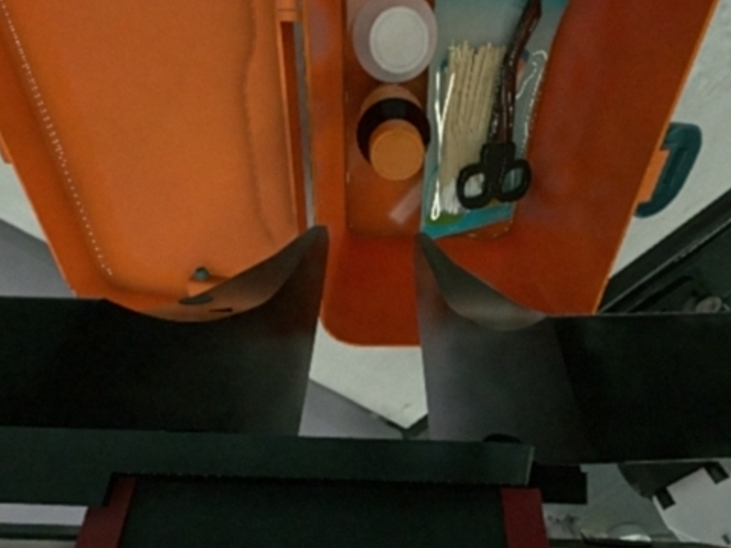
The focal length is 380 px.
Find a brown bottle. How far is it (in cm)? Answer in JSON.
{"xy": [393, 102], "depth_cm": 21.6}
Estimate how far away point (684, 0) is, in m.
0.15
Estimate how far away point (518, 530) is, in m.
0.03
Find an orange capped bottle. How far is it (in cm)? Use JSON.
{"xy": [389, 156], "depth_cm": 19.8}
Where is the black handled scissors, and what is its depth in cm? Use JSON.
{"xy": [494, 175], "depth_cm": 27.8}
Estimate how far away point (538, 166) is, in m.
0.28
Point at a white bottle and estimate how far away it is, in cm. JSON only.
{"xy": [402, 44], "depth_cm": 17.1}
